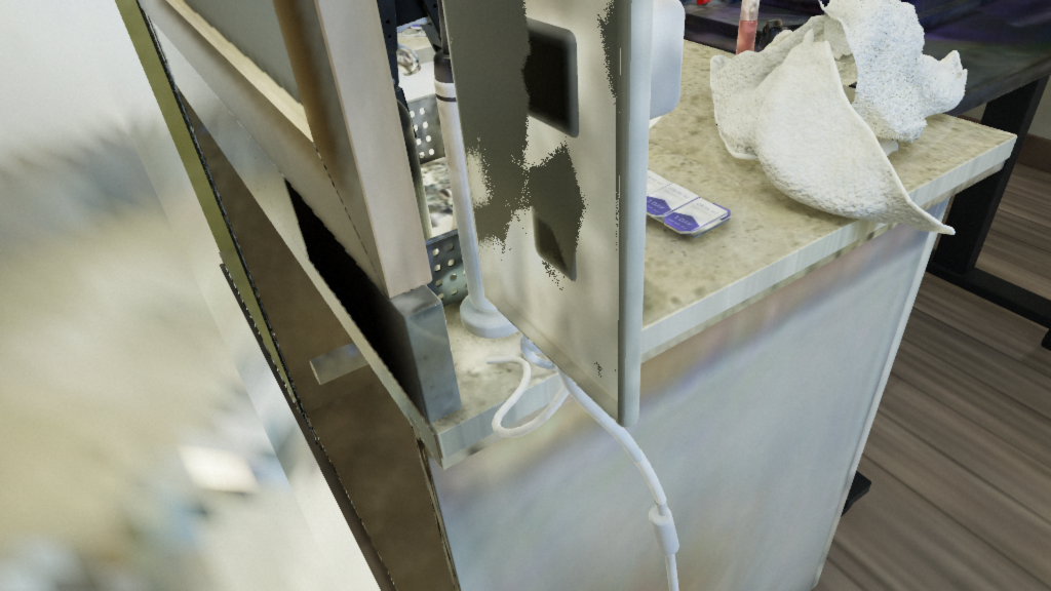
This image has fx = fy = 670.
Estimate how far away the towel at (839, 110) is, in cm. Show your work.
True span ≈ 17.6 cm
Endpoints: (713, 101), (925, 117)
Apparent span = sqrt((925 - 713)^2 + (117 - 101)^2) = 213 px
Distance = focal length * true span / apparent span = 670 * 17.6 / 213 = 55.4 cm
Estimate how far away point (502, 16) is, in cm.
13.7
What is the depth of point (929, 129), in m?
0.599
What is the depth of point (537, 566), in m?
0.534
